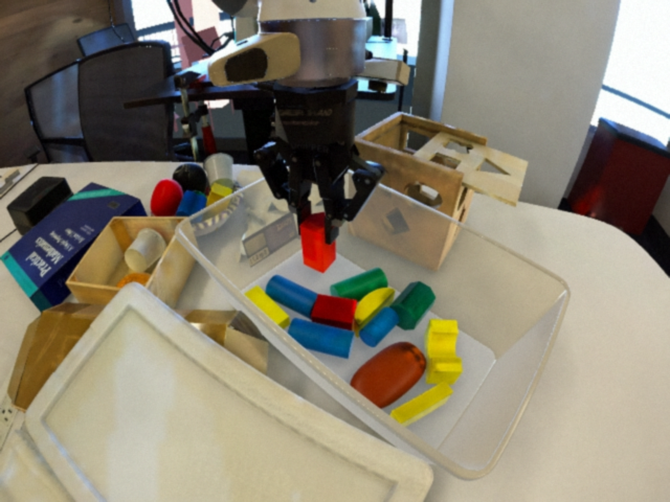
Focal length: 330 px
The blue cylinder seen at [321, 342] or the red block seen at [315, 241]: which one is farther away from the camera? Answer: The red block.
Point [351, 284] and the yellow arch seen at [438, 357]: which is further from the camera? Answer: Point [351, 284].
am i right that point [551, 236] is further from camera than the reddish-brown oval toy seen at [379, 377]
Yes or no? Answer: Yes.
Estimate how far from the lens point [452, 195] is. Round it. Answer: 34 cm.
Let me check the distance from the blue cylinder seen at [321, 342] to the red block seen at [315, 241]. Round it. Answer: 11 cm.
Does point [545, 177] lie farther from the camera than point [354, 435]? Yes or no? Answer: Yes.
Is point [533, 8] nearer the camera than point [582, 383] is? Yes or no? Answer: No.
